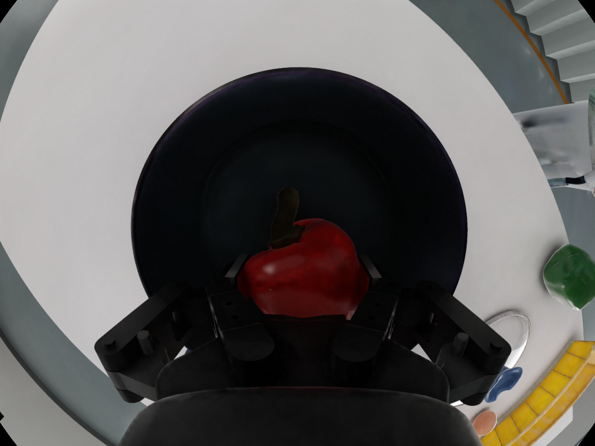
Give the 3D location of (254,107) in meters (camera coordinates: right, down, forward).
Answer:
(-0.023, -0.063, 0.123)

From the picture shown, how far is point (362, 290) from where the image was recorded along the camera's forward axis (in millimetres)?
128

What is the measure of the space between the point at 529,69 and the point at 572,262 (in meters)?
1.465

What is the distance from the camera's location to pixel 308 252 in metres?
0.115

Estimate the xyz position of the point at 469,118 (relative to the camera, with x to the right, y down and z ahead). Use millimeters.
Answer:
(152, -92, 167)

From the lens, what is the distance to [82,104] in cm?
16.6

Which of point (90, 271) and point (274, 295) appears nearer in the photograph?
point (274, 295)

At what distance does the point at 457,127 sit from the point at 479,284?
158 mm

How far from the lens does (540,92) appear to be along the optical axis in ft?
2.518

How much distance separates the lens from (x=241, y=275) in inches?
4.94

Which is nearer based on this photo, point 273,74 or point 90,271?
point 273,74

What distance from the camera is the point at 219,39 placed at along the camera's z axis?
0.515 feet

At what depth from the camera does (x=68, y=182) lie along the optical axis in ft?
0.605

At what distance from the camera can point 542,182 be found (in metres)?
0.176

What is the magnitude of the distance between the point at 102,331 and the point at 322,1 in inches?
16.98

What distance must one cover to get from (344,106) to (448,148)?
0.377 ft
